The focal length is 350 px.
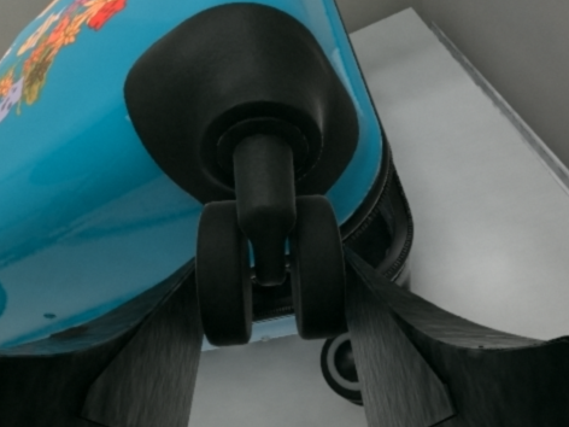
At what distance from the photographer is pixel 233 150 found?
12.6 cm

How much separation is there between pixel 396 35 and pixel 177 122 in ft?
1.753

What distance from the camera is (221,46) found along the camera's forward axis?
12.3 centimetres

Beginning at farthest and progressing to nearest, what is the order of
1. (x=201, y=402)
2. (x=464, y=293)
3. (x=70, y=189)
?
(x=201, y=402) → (x=464, y=293) → (x=70, y=189)

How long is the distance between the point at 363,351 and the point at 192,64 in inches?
4.45

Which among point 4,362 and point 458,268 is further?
point 458,268

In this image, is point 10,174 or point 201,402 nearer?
point 10,174

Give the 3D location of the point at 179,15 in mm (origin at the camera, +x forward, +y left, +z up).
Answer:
(144, 44, 82)

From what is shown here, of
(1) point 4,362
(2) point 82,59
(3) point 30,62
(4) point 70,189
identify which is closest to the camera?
(1) point 4,362

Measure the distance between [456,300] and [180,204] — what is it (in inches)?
10.72

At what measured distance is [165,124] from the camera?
5.11 inches

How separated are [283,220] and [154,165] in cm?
6.5

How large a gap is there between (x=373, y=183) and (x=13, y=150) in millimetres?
188

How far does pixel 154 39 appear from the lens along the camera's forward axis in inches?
5.68

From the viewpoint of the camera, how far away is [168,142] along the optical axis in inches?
5.22

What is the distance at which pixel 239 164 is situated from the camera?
0.390 feet

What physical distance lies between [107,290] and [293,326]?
154 mm

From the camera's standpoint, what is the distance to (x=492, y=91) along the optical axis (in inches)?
18.78

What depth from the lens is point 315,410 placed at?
1.029 ft

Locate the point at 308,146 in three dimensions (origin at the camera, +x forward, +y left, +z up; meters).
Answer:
(0.130, -0.008, 0.025)

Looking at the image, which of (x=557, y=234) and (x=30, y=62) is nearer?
(x=30, y=62)

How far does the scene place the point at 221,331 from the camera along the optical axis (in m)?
0.115

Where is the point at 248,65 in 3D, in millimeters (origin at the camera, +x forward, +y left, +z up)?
(121, 12, 51)
